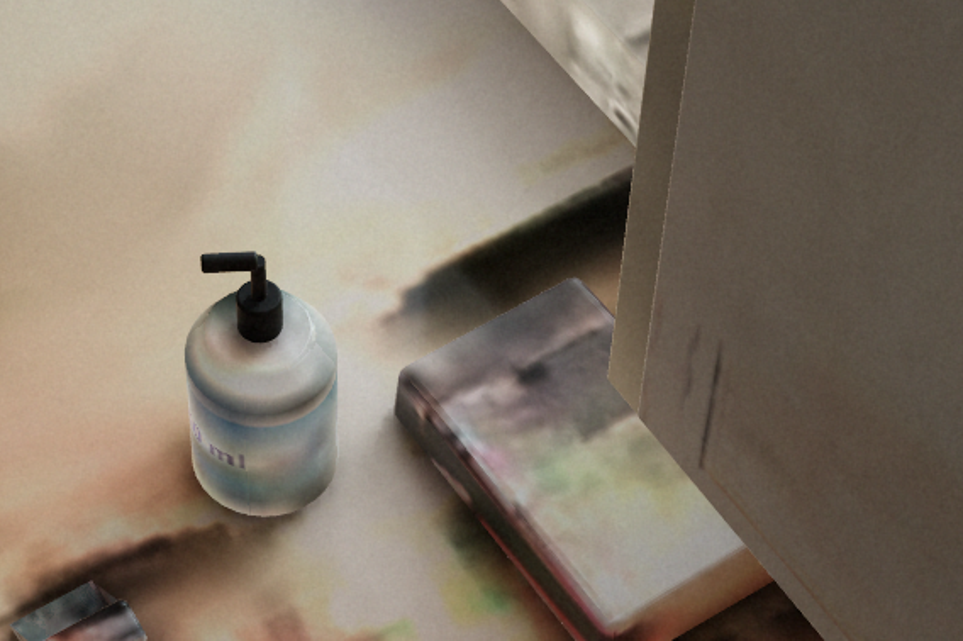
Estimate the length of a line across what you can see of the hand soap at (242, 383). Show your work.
Real size ≈ 7.9 cm
Endpoints: (186, 385), (337, 382)
Size in the image = √((337 − 186)² + (385 − 382)²) = 151 px
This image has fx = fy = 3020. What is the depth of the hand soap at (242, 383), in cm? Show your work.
Distance = focal length × real size / size in the image = 3020 × 7.9 / 151 = 158.0 cm
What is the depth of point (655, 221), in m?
1.146
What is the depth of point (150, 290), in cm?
172.8
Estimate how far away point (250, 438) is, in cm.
157.7
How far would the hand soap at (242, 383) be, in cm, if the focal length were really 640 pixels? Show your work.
Distance = focal length × real size / size in the image = 640 × 7.9 / 151 = 33.5 cm
